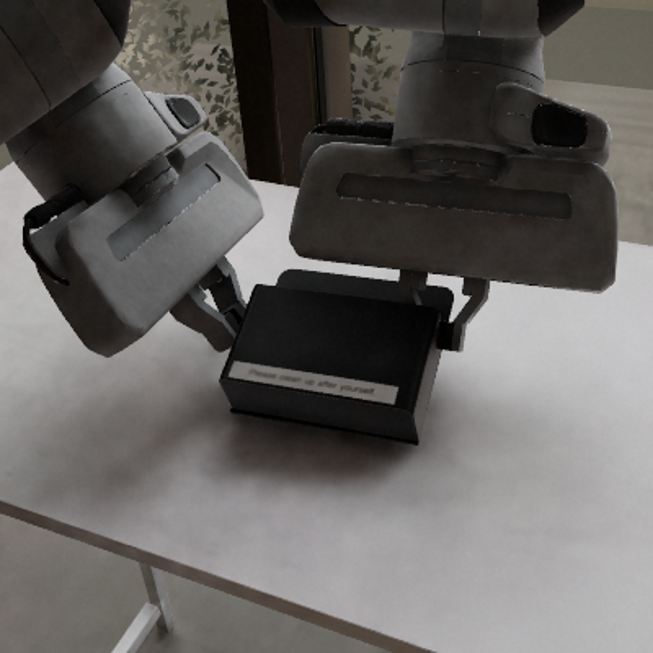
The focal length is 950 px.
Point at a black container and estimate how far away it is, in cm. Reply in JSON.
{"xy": [325, 342], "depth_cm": 57.7}
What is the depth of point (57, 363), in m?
0.668
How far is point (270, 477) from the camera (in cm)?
56.6
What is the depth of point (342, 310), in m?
0.588
